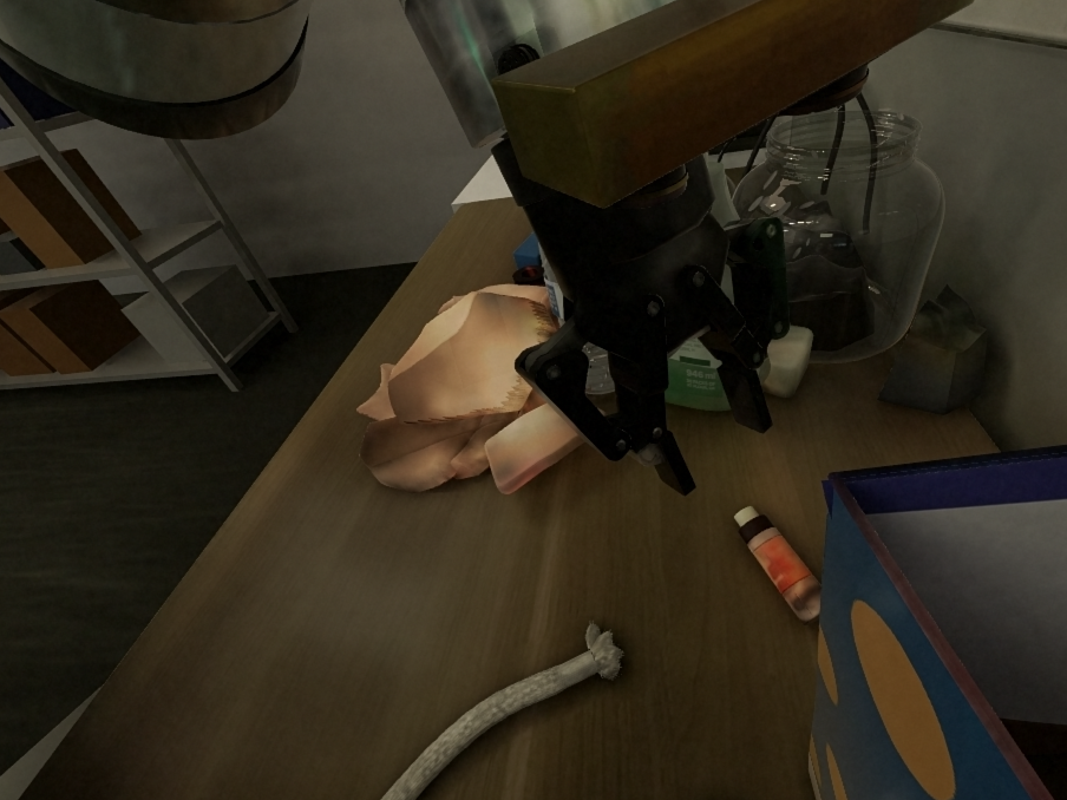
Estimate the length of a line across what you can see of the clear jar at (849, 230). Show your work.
Real size ≈ 22.5 cm
Edge pixels: (811, 114), (888, 349)
Size in pixels = √((888 - 811)² + (349 - 114)²) = 247 px
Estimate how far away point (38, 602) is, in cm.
123.0
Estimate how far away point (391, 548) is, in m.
0.365
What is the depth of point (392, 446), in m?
0.415
